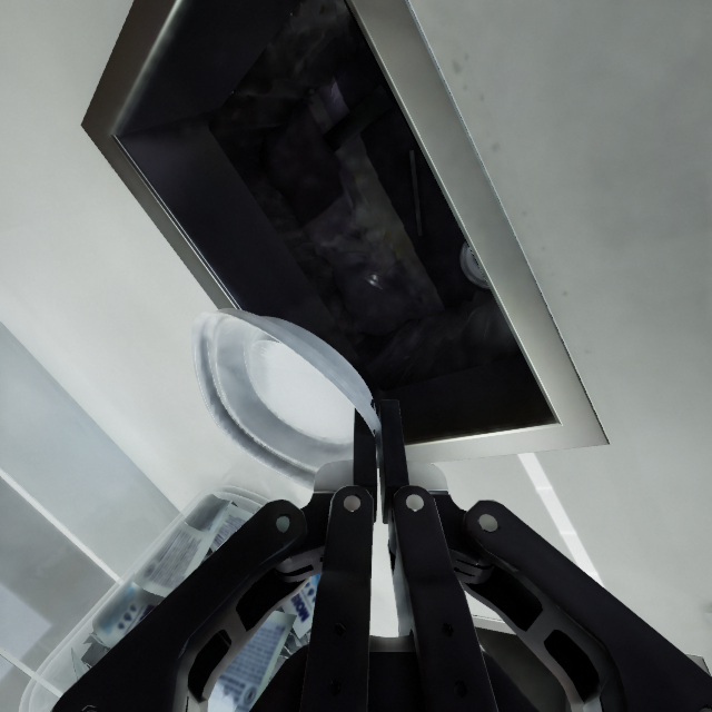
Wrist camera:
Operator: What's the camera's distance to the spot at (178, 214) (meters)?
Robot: 0.235 m
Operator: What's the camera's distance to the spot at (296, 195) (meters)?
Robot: 0.602 m
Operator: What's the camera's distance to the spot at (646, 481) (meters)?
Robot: 0.187 m
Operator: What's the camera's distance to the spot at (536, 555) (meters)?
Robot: 0.089 m
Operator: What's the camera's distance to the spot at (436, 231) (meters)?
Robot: 0.535 m
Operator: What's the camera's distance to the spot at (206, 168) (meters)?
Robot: 0.261 m
